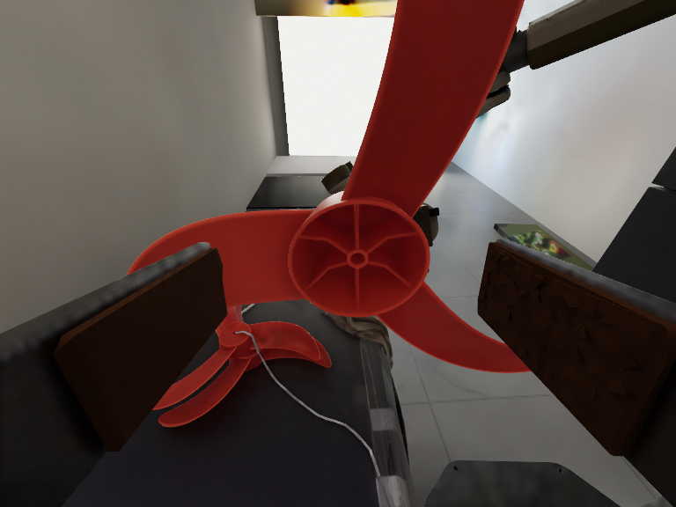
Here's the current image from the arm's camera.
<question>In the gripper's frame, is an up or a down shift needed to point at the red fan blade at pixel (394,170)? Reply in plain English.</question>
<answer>In the tool frame, pointing straight at the red fan blade at pixel (394,170) requires the gripper to move up.</answer>
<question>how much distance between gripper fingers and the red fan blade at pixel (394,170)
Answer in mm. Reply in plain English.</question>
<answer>From the end effector fingertips to the red fan blade at pixel (394,170) it is 71 millimeters.</answer>
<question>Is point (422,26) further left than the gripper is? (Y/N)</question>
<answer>N.</answer>
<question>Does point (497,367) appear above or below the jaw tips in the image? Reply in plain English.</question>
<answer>Point (497,367) appears below the jaw tips in the image.</answer>
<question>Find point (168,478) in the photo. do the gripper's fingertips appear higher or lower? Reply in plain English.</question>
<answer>The gripper's fingertips are higher in the photo.</answer>
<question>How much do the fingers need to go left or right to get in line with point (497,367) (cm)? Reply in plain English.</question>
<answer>The left/right displacement of point (497,367) relative to the tool tip is 12.7 centimeters to the right.</answer>
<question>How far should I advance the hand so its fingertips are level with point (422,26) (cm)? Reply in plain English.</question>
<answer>In the gripper's forward direction, the gap from the tips to point (422,26) measures 4.1 centimeters.</answer>
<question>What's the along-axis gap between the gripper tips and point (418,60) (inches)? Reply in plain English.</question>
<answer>Only counting the approach direction, point (418,60) is forward of the fingertip plane by 1.7 inches.</answer>
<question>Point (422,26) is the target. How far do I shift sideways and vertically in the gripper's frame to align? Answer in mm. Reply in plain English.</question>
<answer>To line the gripper up with point (422,26) in its own frame, it should move 27 millimeters to the right and 87 millimeters up.</answer>
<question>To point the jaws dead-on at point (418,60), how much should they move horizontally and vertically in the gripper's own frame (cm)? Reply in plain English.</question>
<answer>The in-plane displacement from the gripper axis to point (418,60) amounts to 2.7 centimeters to the right and 7.7 centimeters up.</answer>
